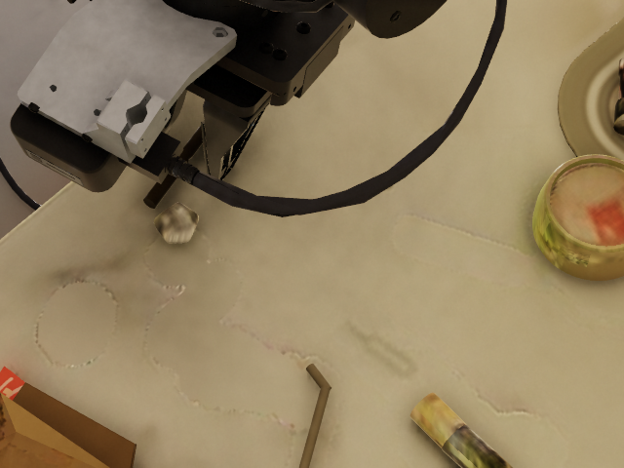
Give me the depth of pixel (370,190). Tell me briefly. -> 0.74 meters.
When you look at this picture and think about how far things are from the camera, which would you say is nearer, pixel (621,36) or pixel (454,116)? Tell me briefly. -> Closer: pixel (454,116)
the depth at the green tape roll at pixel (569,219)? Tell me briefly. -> Approximately 0.85 meters.
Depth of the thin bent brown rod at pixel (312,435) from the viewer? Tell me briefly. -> Its depth is about 0.81 meters.
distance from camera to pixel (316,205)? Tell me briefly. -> It's about 0.74 meters away.
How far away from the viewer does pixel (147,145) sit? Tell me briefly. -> About 0.73 meters.
